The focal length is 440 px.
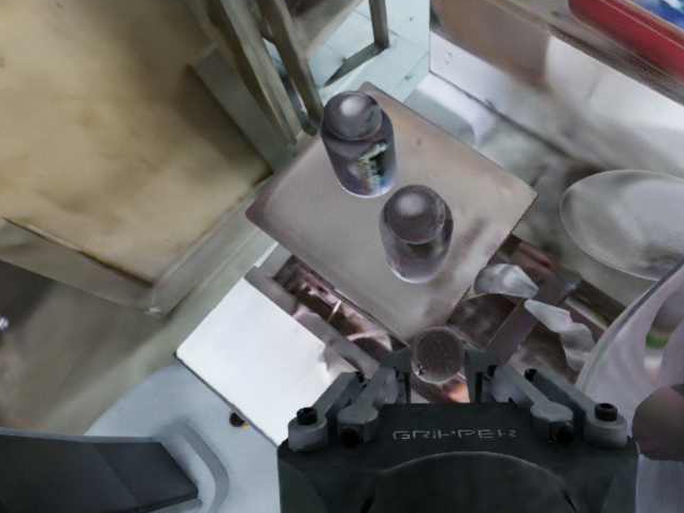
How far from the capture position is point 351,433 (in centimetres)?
11.3

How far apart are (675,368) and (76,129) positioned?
1.13 metres

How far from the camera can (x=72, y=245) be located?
1184mm

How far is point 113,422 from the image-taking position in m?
1.20

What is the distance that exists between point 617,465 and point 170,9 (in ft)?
3.76

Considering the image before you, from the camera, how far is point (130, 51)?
1001 mm

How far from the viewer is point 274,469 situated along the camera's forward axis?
3.576 ft

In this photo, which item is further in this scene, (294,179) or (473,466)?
(294,179)

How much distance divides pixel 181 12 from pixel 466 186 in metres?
0.92

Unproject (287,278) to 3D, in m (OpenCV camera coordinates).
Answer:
(-0.058, 0.026, 0.540)

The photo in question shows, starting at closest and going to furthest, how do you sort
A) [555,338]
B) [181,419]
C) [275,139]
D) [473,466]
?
[473,466]
[555,338]
[181,419]
[275,139]

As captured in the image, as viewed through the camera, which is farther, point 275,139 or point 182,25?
point 275,139

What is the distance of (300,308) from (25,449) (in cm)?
46.9

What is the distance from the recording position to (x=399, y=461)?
0.10m

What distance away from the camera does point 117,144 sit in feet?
3.62

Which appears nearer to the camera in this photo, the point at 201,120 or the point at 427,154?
the point at 427,154

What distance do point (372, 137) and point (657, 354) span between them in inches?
10.92

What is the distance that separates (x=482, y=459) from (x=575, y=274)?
1.017 feet

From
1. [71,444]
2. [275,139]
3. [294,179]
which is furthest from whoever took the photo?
[275,139]

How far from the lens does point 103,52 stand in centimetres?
97.1

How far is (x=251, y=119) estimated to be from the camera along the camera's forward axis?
1.29m

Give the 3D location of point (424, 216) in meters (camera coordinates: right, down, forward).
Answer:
(0.051, -0.023, 0.259)

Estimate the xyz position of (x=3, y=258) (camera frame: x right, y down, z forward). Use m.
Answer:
(-0.698, 0.007, 1.062)
